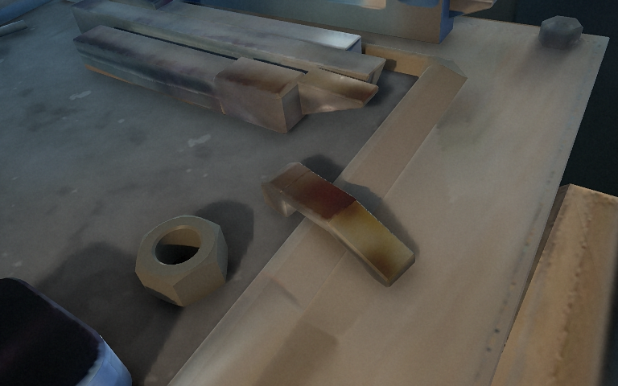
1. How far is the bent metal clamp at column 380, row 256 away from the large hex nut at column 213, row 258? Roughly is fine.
around 4 cm
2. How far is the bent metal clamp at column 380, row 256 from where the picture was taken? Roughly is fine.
around 13 cm
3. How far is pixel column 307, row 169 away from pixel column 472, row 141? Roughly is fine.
around 6 cm
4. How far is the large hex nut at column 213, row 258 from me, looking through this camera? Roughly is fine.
around 13 cm
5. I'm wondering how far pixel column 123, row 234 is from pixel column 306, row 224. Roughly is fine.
around 6 cm
